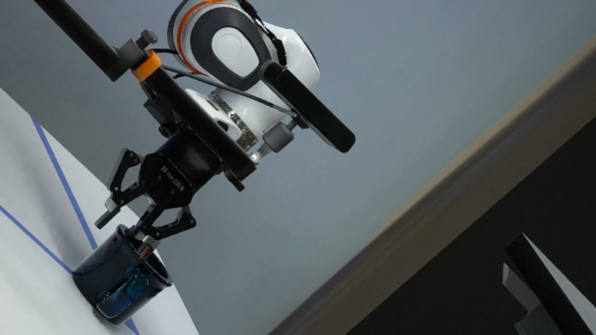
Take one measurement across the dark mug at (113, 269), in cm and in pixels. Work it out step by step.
Actual span ≈ 9.6 cm
Edges: (95, 249), (145, 304)
Apparent span = √((145 − 95)² + (304 − 249)²) = 74 px
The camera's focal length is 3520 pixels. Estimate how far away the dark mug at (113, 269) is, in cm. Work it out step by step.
Depth = focal length × actual span / apparent span = 3520 × 9.6 / 74 = 456.6 cm
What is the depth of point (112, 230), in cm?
504.0
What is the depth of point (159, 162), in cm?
453.9
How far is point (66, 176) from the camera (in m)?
5.051
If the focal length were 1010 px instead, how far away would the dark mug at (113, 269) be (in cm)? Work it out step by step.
Depth = focal length × actual span / apparent span = 1010 × 9.6 / 74 = 131.0 cm
